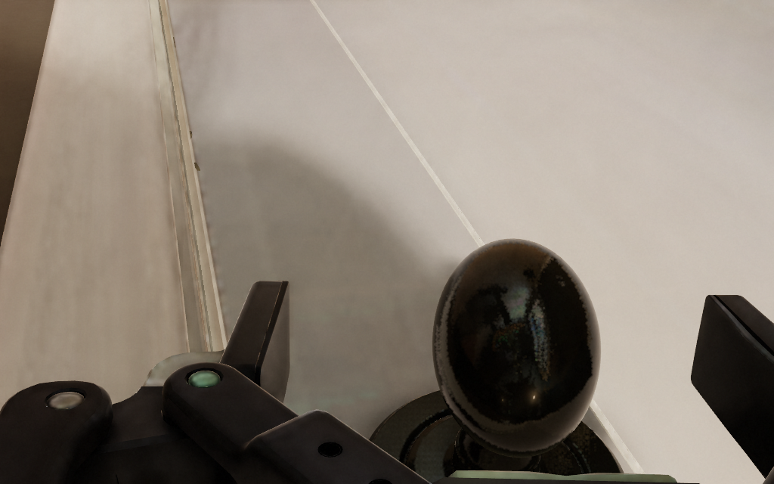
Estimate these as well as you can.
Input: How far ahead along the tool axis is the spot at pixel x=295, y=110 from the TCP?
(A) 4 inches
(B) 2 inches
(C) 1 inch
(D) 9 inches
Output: (D)
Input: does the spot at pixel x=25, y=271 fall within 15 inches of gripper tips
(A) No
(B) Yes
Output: (B)
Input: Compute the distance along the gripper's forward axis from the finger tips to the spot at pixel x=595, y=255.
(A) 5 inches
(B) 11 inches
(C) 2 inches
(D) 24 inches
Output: (A)
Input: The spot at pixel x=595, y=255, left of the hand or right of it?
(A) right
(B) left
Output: (A)
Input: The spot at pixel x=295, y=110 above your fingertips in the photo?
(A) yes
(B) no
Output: (A)
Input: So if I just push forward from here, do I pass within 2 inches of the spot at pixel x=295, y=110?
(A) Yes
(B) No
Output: (B)
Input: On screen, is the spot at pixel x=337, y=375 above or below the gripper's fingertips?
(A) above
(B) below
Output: (B)
